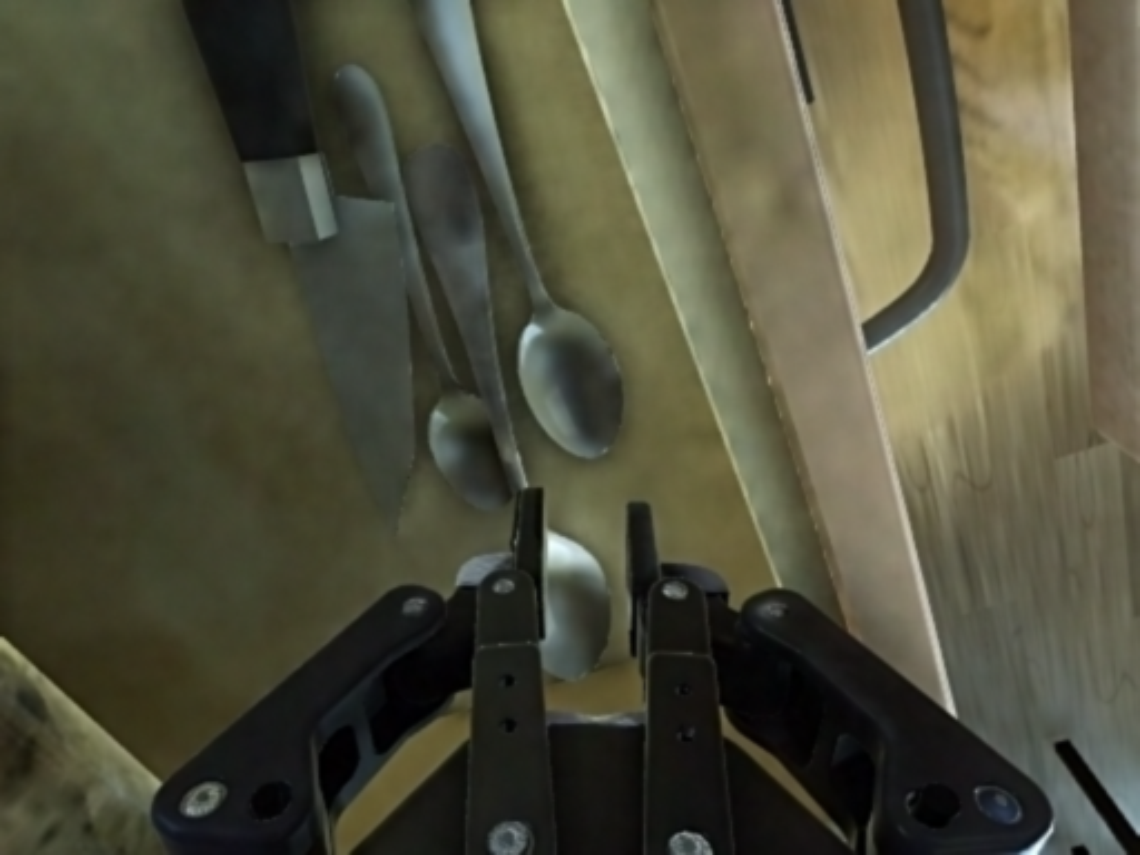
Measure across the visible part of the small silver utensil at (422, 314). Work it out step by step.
Actual size ≈ 14.5 cm
Edges: (344, 64), (483, 509)
Size in the image = √((483 - 344)² + (509 - 64)²) = 466 px
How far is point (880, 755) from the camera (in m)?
0.110
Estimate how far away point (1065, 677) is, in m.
1.341
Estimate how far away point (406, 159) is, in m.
0.202
